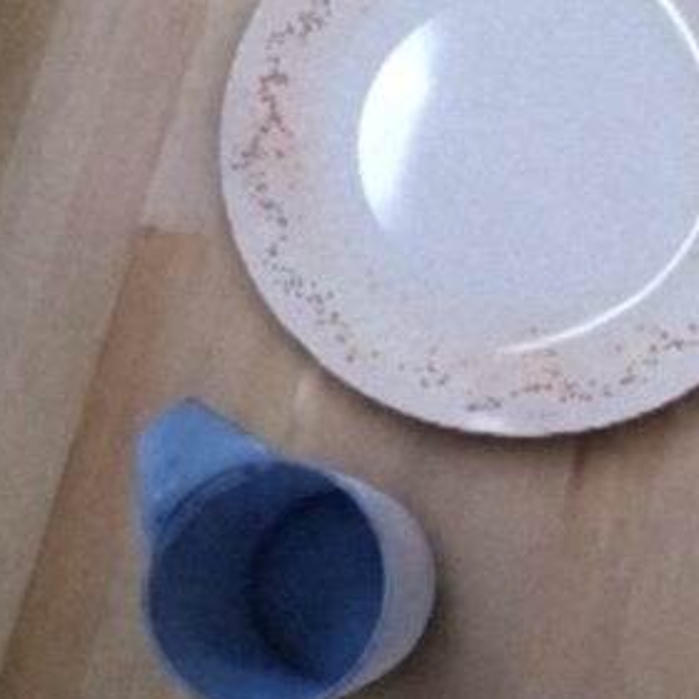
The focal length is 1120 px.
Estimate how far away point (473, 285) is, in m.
0.464
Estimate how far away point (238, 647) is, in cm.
40.8
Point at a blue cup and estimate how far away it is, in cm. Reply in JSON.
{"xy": [320, 545], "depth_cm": 44.5}
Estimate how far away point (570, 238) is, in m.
0.465
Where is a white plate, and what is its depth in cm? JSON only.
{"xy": [443, 56], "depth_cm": 48.9}
